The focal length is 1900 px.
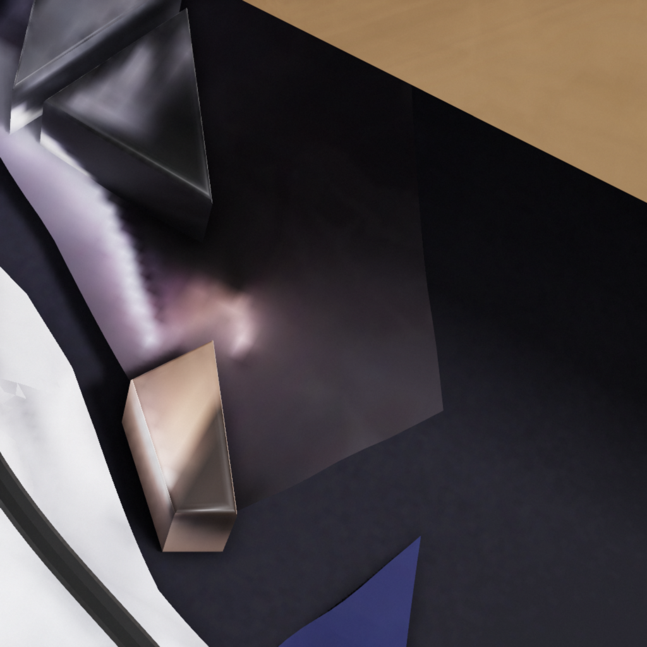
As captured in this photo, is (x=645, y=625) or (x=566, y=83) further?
(x=645, y=625)

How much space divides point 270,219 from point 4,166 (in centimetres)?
7.1

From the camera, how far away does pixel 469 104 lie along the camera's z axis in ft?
1.177

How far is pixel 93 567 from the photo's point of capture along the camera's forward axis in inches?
16.09

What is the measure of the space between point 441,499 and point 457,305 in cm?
5.5

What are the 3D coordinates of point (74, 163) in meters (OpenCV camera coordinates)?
(-0.064, -0.041, 0.484)

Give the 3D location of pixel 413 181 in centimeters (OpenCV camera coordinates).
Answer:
(2.3, -3.7, 49.1)

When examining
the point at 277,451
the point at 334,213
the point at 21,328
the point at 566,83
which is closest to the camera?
the point at 566,83

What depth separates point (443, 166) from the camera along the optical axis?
518 millimetres

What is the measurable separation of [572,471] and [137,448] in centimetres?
11.3

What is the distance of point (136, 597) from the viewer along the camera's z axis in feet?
1.338

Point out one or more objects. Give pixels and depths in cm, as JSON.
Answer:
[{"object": "beige angular block", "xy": [164, 423], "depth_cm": 43.9}, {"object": "dark grey angular block", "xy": [139, 131], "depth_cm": 46.6}]

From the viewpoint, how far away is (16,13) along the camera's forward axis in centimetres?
50.3

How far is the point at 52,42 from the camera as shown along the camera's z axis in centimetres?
47.3

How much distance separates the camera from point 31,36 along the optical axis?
473 millimetres

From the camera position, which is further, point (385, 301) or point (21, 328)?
point (385, 301)

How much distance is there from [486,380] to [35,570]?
0.138 m

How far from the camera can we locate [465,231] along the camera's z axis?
0.511m
